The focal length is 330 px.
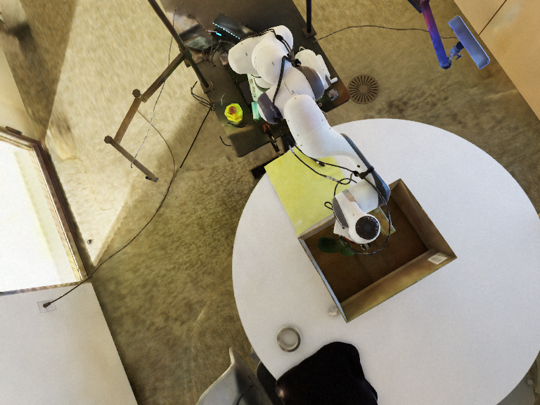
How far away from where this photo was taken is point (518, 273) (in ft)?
4.53

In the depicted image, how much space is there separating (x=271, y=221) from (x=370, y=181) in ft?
2.14

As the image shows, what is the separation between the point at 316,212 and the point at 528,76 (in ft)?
5.68

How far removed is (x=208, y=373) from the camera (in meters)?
2.19

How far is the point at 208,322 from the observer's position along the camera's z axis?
87.89 inches

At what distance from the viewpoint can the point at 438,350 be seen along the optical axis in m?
1.38

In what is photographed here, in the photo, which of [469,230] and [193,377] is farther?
[193,377]

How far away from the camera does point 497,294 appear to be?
1381mm

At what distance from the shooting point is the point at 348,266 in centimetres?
146.2

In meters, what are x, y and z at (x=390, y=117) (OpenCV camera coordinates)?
(0.837, -0.588, 2.268)

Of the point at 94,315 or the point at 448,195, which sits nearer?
the point at 448,195

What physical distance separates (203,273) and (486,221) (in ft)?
5.58

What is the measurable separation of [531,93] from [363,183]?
188.6cm

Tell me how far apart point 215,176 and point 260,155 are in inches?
14.27

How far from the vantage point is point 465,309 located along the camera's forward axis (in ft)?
4.56

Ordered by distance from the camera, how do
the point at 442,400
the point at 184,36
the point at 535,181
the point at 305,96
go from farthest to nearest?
1. the point at 535,181
2. the point at 184,36
3. the point at 442,400
4. the point at 305,96

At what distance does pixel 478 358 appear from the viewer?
4.452ft

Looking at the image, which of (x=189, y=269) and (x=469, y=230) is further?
(x=189, y=269)

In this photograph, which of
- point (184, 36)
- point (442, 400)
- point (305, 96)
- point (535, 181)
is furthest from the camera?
point (535, 181)

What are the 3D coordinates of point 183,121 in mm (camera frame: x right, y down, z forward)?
(-649, -606, 2461)

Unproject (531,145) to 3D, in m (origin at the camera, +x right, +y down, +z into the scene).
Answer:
(1.700, -0.368, 2.127)

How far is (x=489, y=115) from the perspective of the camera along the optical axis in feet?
7.17

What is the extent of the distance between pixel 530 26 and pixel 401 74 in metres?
0.72
